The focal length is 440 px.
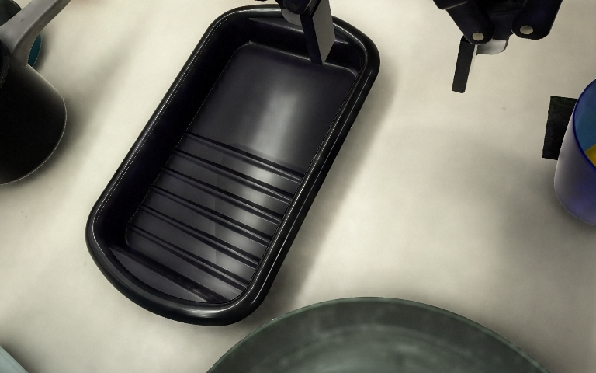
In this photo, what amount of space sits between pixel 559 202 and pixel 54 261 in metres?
0.373

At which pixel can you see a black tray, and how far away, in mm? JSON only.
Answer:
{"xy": [192, 163], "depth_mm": 355}

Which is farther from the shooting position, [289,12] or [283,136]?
[283,136]

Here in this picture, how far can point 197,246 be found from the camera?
1.069 ft

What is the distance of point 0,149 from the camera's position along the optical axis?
34.6 cm

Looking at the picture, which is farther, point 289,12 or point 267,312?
point 267,312

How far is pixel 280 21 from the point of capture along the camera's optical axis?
0.359m

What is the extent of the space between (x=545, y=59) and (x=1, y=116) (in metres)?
0.410

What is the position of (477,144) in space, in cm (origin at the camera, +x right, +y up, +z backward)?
(12.8, 2.9, -31.3)

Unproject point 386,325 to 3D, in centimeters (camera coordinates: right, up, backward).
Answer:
(5.2, -8.3, -26.2)

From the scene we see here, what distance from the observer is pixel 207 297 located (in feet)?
0.947

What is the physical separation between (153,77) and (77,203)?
13.0 centimetres

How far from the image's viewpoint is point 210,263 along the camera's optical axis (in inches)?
12.54

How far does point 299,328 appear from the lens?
0.265 meters

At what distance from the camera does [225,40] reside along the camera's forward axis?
37.9cm

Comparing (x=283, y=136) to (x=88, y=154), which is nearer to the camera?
(x=283, y=136)

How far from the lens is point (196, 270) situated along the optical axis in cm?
31.9

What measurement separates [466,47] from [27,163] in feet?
1.157
